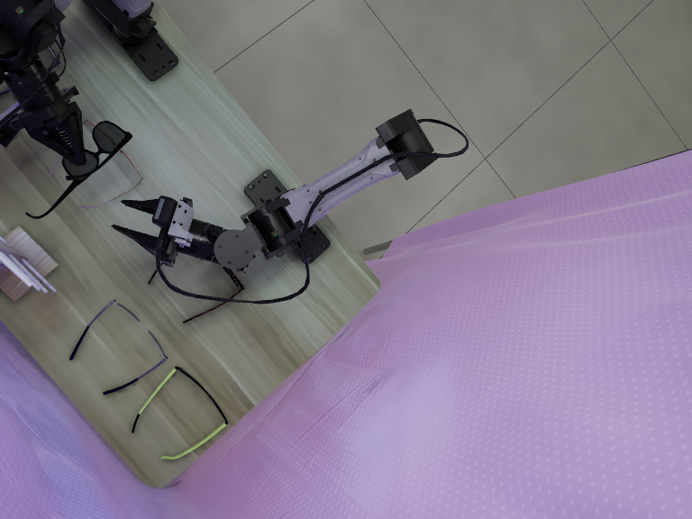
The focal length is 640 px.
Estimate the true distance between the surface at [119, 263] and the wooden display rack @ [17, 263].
9.5 inches
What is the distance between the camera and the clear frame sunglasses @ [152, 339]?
45.3 inches
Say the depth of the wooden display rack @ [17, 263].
37.5 inches
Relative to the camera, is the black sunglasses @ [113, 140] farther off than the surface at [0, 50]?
Yes
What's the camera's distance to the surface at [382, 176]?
38.0 inches
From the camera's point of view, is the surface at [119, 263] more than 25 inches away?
Yes
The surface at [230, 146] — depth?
50.2 inches
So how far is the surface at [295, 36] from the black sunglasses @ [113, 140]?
52.3 inches
